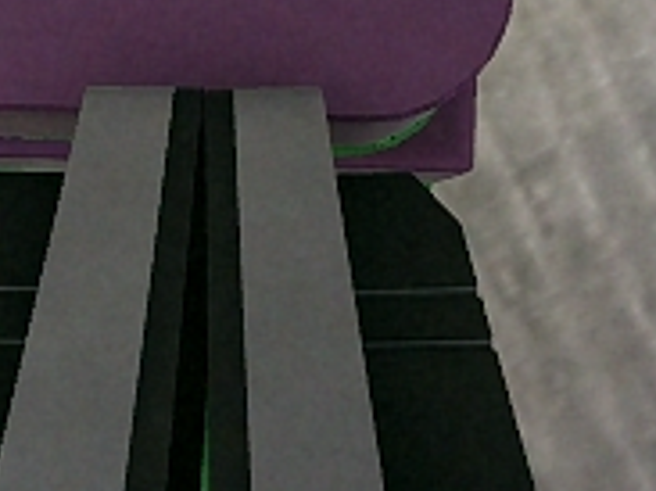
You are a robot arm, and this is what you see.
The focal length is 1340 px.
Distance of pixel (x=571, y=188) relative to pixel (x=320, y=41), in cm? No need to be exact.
8cm
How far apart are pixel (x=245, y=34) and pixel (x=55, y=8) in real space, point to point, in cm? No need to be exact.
1cm
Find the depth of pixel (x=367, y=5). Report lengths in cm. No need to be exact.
8cm
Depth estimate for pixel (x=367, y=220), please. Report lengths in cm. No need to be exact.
7cm
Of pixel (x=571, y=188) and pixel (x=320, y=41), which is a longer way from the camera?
pixel (x=571, y=188)
